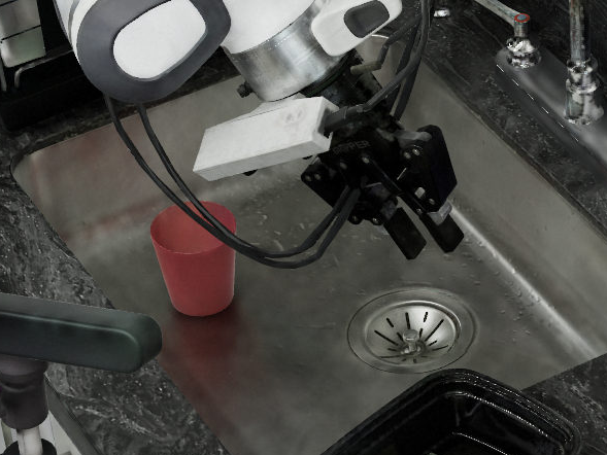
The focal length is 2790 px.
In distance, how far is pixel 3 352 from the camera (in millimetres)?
1637

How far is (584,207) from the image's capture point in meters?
2.383

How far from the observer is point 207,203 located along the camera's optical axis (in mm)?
2534

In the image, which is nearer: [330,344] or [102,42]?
[102,42]

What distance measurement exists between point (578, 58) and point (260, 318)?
0.381m

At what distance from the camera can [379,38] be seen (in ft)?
8.646

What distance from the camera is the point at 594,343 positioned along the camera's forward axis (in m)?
2.441

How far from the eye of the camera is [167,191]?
2216 millimetres

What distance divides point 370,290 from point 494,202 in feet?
0.458

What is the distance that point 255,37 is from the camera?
6.699 feet

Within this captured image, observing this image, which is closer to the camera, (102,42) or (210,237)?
(102,42)

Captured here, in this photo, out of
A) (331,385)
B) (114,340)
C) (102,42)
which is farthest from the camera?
(331,385)

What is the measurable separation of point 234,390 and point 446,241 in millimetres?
390

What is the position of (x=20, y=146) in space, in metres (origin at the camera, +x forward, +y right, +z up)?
(2.522, -0.255, 0.073)

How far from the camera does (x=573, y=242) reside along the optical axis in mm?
2428

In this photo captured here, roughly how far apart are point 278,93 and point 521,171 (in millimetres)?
466

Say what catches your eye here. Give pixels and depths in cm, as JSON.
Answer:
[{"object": "black plastic tray", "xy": [506, 418], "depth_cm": 213.9}]

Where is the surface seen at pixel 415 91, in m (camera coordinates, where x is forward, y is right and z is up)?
(2.631, 0.106, 0.129)
